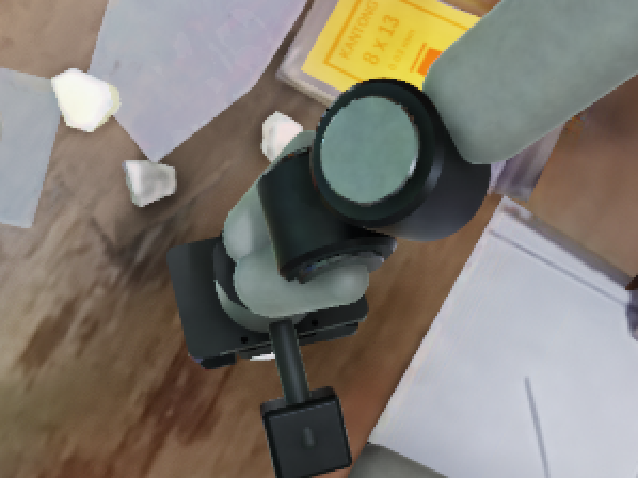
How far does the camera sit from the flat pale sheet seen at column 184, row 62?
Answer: 0.80m
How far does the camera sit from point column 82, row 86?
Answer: 0.78m
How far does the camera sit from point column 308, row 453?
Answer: 0.60m
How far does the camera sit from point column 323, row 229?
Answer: 0.51m
